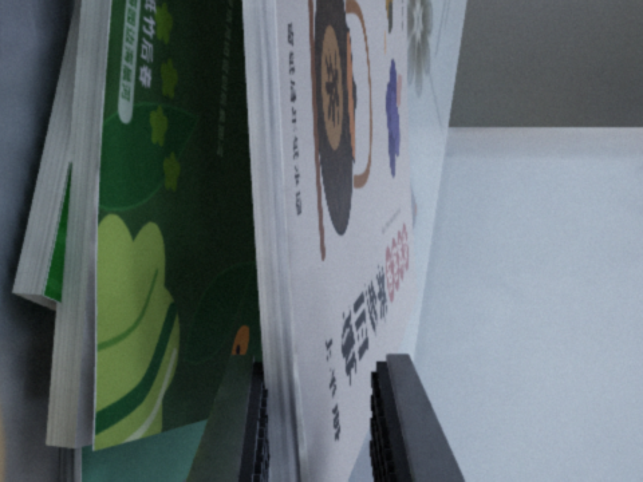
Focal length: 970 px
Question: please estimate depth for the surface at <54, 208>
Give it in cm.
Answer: 16.6 centimetres

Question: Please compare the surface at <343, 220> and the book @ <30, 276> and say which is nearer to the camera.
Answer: The book @ <30, 276>

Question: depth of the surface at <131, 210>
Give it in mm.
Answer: 178 millimetres

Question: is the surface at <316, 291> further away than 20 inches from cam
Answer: Nope

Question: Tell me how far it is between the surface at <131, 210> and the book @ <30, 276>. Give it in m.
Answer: 0.024 metres

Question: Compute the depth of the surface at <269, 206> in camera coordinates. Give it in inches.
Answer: 6.7 inches

